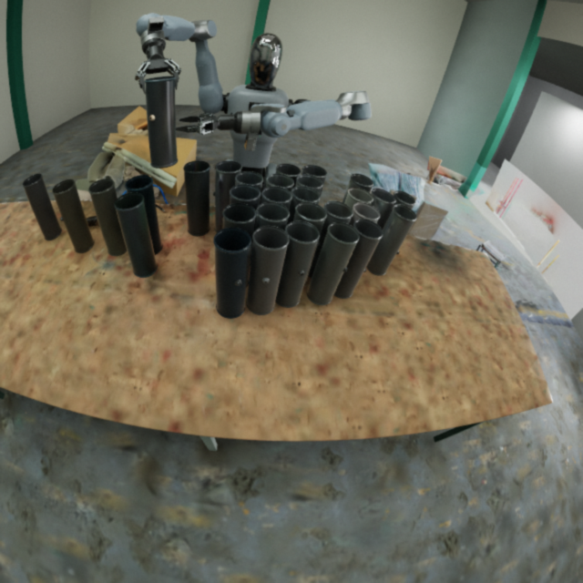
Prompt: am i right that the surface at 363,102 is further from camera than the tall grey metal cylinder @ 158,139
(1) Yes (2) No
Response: (1)

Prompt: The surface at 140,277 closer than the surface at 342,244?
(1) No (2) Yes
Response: (1)

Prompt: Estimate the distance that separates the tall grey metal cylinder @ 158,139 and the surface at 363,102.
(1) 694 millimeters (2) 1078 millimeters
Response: (1)

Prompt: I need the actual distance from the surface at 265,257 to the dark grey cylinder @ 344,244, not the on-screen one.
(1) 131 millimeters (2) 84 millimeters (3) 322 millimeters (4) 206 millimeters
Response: (4)

